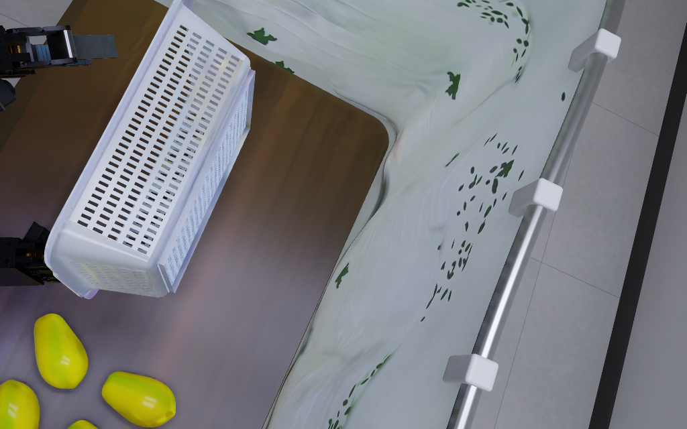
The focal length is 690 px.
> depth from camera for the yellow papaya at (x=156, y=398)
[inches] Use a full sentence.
In camera coordinates, the yellow papaya at (x=156, y=398) has a depth of 39.9 inches.
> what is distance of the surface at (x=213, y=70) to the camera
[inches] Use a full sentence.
The distance from the camera to the surface at (x=213, y=70) is 30.2 inches.
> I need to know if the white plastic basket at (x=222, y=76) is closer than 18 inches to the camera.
No
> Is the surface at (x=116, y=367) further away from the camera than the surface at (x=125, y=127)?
Yes
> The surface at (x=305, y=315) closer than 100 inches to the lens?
Yes
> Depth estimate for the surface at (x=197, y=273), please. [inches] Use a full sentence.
The surface at (x=197, y=273) sits 44.6 inches from the camera.
